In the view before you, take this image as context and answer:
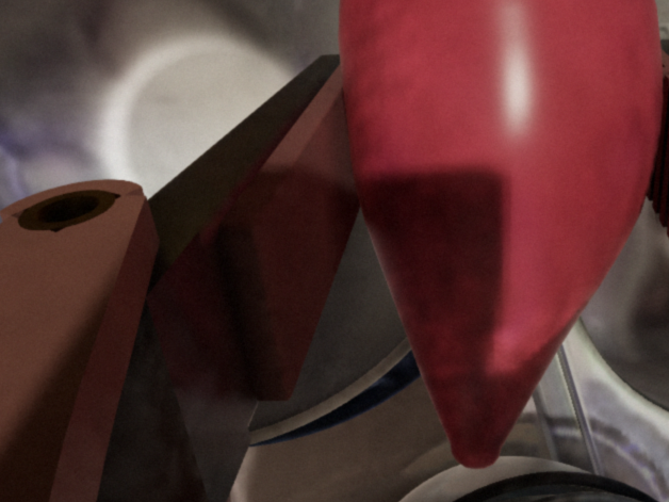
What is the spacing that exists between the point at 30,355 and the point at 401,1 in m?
0.055

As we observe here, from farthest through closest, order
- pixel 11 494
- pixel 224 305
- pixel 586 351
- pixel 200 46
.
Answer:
pixel 586 351
pixel 200 46
pixel 224 305
pixel 11 494

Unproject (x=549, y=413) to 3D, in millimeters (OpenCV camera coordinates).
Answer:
(93, 69, 272)

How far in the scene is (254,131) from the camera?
2.89 inches

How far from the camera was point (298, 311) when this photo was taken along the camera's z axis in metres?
0.068

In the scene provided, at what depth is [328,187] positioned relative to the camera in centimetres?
8.0

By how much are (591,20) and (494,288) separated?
0.106 ft

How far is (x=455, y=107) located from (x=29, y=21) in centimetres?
14.7

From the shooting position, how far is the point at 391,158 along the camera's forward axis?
2.97 inches

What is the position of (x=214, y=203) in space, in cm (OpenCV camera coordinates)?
(-1.0, -0.4, 5.8)

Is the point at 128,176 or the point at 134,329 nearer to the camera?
the point at 134,329

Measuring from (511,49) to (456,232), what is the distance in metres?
0.021

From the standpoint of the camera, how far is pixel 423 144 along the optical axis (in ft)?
0.235

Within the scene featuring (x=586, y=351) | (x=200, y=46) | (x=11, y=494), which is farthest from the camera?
(x=586, y=351)

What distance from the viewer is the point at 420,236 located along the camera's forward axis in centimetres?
7.6

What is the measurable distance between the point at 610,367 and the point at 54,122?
24.4cm

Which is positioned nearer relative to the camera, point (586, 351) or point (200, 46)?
point (200, 46)

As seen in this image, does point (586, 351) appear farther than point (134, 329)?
Yes

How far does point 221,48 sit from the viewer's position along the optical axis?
190 mm

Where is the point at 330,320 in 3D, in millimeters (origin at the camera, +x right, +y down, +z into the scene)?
(0, 17, 171)

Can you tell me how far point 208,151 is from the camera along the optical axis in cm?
7.0

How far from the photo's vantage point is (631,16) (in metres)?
0.068
